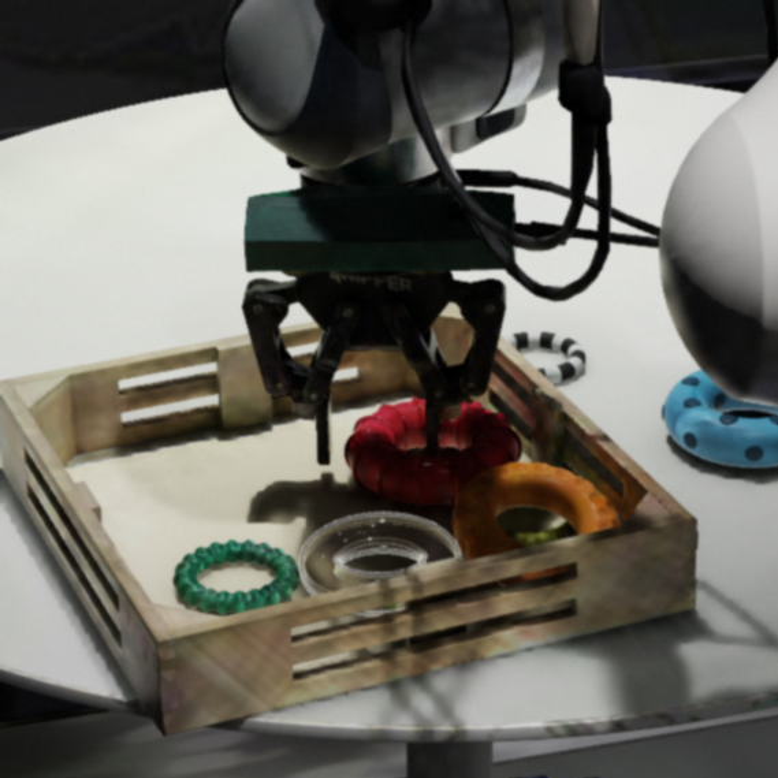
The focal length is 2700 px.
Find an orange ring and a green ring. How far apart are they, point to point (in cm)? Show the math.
Orange ring: at (471, 506), depth ≈ 139.6 cm
Green ring: at (278, 592), depth ≈ 138.0 cm
Offset across the image ≈ 10.8 cm
Depth offset = 139.6 - 138.0 = 1.6 cm
Straight-line distance = sqrt(offset across the image^2 + depth offset^2) = sqrt(10.8^2 + 1.6^2) = 10.9 cm
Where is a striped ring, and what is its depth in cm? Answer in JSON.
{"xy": [568, 349], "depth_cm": 163.9}
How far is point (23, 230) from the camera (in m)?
1.832
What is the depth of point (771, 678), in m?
1.322
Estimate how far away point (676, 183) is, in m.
0.869
